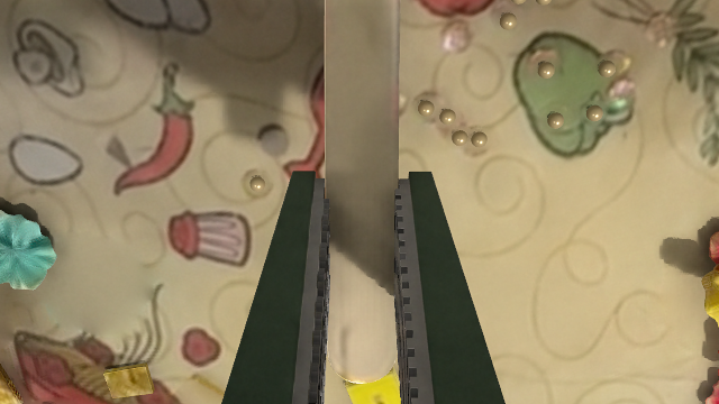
Q: At what distance from the camera does the gold rectangular tile at (133, 374) appear?
(A) 25 centimeters (B) 13 centimeters
A: (A) 25 centimeters
Q: Which is nearer in depth, the surface at (271, 394) or the surface at (454, 257)?
(A) the surface at (454, 257) (B) the surface at (271, 394)
A: (B) the surface at (271, 394)
Q: In this image, which is closer: the surface at (345, 372) or the surface at (279, 233)?
(A) the surface at (279, 233) (B) the surface at (345, 372)
A: (A) the surface at (279, 233)
Q: is the camera less than 40 centimeters away from the surface at (409, 209)
(A) No (B) Yes
A: (B) Yes
Q: What is the distance between the surface at (454, 257) and the surface at (394, 48), measured point to point?
(A) 5 centimeters (B) 8 centimeters (C) 2 centimeters
A: (A) 5 centimeters
Q: Give the depth of the surface at (347, 71) relative to the camera.
(A) 30 centimeters (B) 16 centimeters
A: (B) 16 centimeters
Q: the surface at (394, 48) further than 30 centimeters from cam
(A) No (B) Yes
A: (A) No
